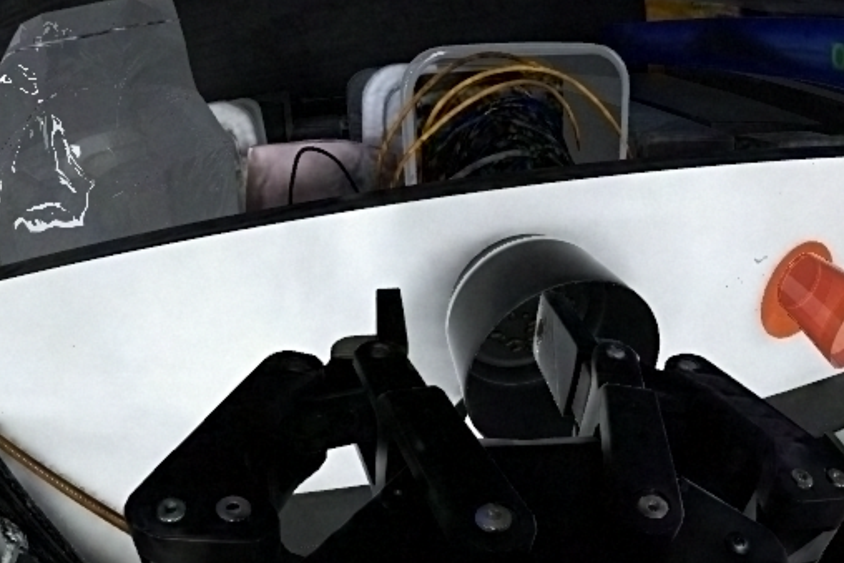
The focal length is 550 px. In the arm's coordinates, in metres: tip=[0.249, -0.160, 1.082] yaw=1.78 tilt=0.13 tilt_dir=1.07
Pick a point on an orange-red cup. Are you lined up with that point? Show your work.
Orange-red cup: at (834, 324)
Spot straight below the gripper: (341, 61)
Gap right in the image ≈ 0.342 m
Gap up in the image ≈ -0.076 m
Image right, in the arm's axes = (cos(yaw), sin(yaw)) = (cos(1.78), sin(1.78)) = (-0.208, 0.978)
Image up, in the arm's axes = (-sin(yaw), cos(yaw)) = (-0.978, -0.208)
Move = gap right · image right + gap up · image up = 0.342 · (-0.208, 0.978) + (-0.076) · (-0.978, -0.208) = (0.003, 0.350) m
New position = tip + move = (0.249, -0.160) + (0.003, 0.350) = (0.252, 0.190) m
Length of the move = √(0.003² + 0.350²) = 0.350 m
Lined up (within 0.02 m)? 0.350 ≥ 0.02, so no
